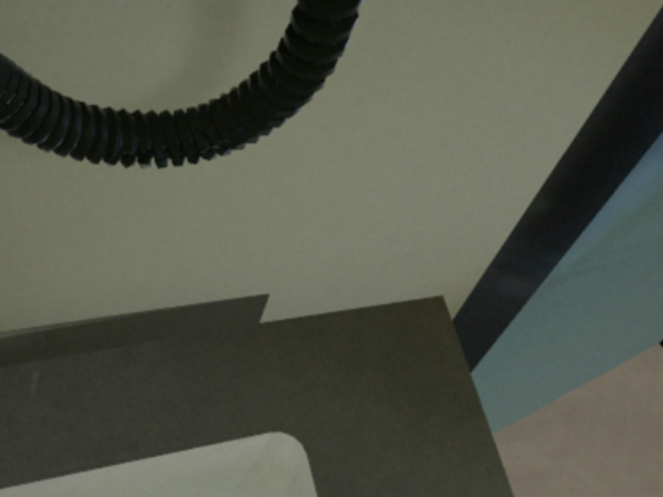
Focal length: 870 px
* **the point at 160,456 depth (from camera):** 67.4cm.
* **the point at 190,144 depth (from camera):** 36.1cm.
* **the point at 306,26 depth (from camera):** 31.6cm.
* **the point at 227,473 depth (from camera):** 73.6cm.
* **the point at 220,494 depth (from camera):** 76.2cm.
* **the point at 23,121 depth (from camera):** 32.6cm.
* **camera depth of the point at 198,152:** 36.5cm.
